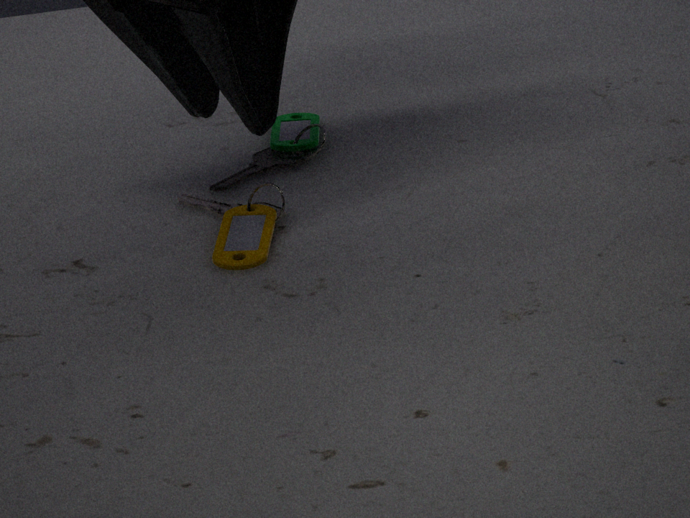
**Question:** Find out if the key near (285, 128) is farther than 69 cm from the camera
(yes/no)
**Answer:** yes

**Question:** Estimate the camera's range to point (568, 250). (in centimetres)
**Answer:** ~73.1 cm

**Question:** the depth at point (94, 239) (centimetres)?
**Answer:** ~77.8 cm

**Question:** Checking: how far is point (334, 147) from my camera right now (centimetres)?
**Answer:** ~84.8 cm

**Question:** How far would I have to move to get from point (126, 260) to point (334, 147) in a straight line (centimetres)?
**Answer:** ~13.2 cm

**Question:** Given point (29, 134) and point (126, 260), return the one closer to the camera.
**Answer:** point (126, 260)

